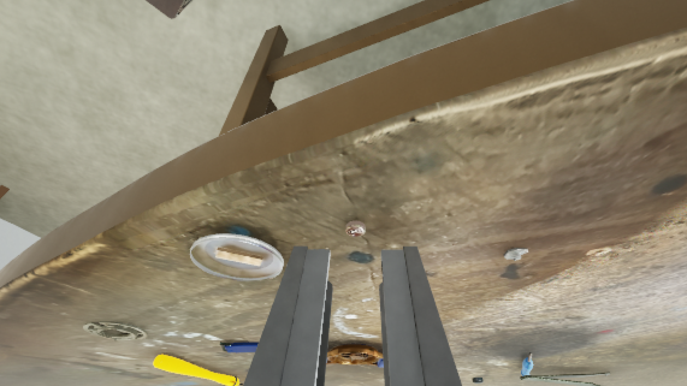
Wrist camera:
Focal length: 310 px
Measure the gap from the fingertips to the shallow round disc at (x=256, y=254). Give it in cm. 4.4 cm
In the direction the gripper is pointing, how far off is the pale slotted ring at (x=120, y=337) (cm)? 4.3 cm
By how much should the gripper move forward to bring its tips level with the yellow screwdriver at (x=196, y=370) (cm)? 6.0 cm
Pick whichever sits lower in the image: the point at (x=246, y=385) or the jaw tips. the point at (x=246, y=385)
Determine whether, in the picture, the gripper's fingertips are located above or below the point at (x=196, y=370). above
